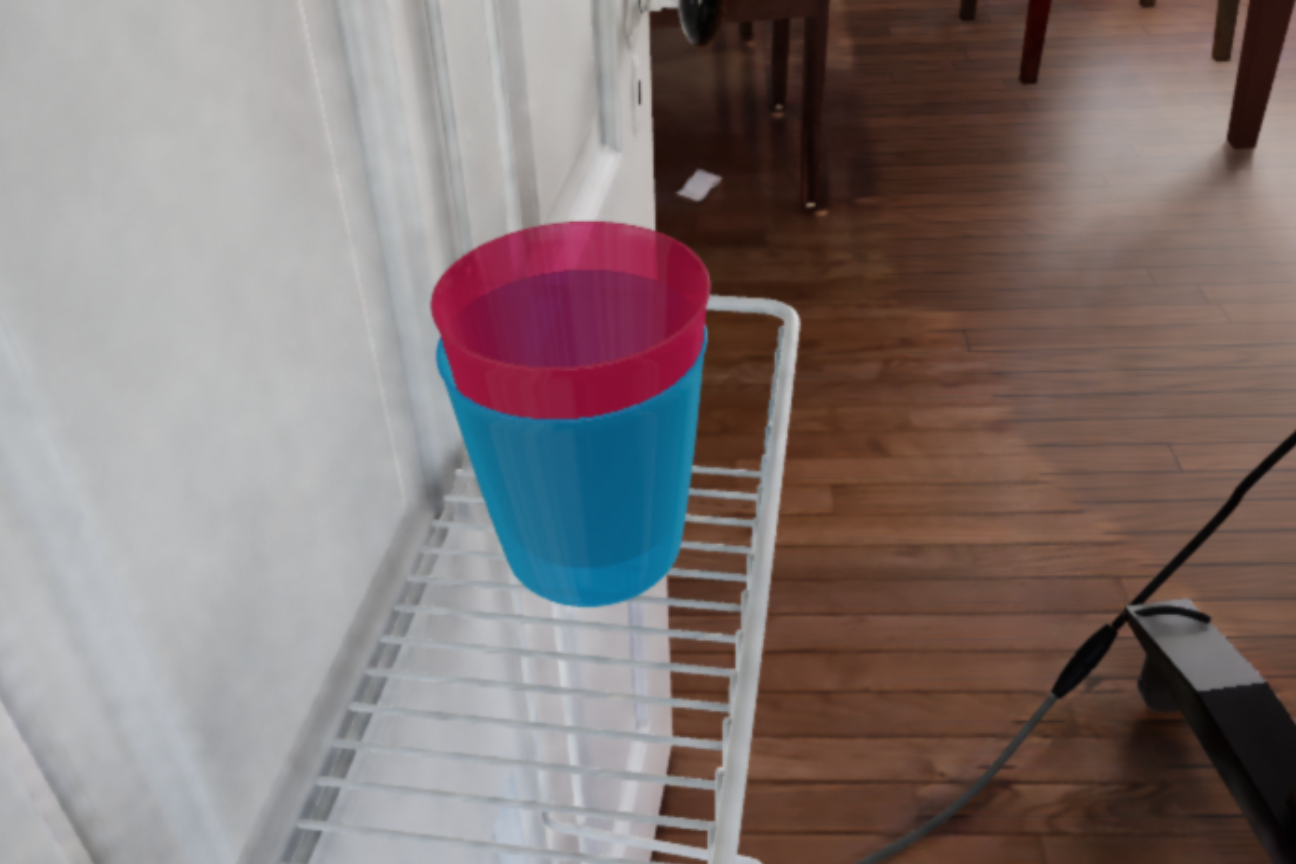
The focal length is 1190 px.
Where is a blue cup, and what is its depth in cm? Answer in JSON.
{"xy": [604, 505], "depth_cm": 33.1}
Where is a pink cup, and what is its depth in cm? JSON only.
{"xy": [615, 298], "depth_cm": 36.9}
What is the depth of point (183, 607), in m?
0.27
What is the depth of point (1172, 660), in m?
1.13
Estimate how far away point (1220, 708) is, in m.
1.07
